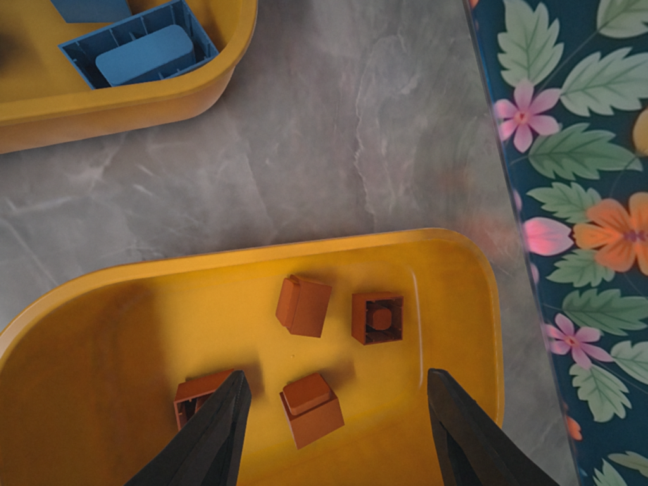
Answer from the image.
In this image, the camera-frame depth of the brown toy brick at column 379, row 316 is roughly 7.6 inches.
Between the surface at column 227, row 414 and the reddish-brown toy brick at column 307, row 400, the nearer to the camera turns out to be the surface at column 227, row 414.
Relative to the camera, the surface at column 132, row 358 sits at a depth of 6.3 inches.
